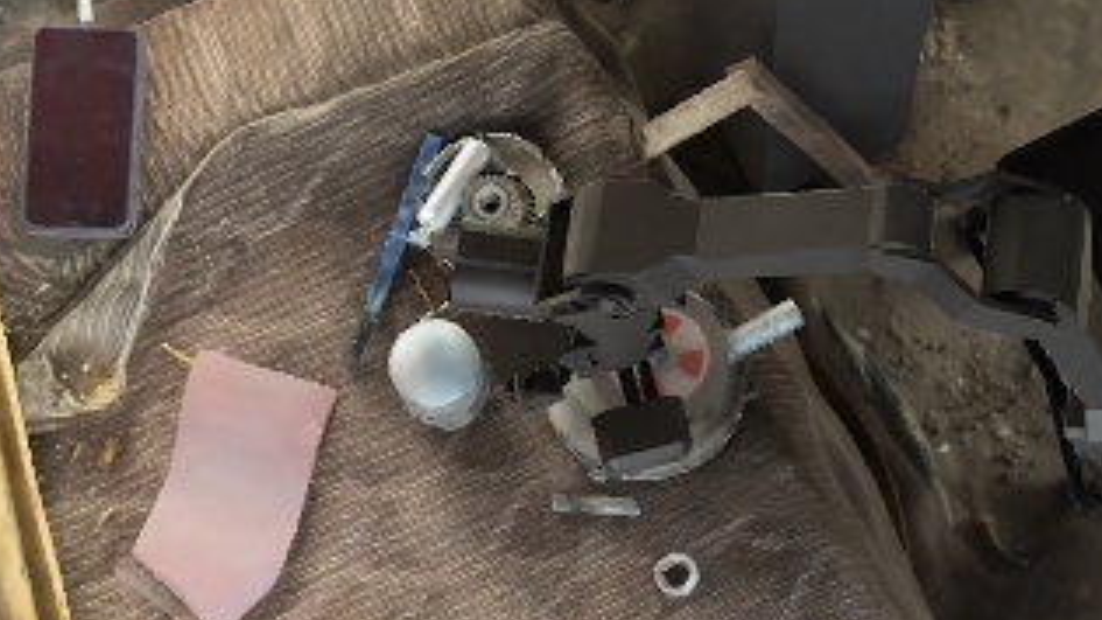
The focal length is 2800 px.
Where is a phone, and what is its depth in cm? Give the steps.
Pixel: (78, 141)
Opposite edges: (76, 238), (89, 24)
Apparent size = sqrt((89 - 76)^2 + (238 - 24)^2) = 214 px
Real size ≈ 15.7 cm
Distance = focal length * real size / apparent size = 2800 * 15.7 / 214 = 205.4 cm
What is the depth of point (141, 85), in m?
1.992
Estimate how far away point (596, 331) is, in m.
1.770
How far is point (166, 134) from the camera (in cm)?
200.4
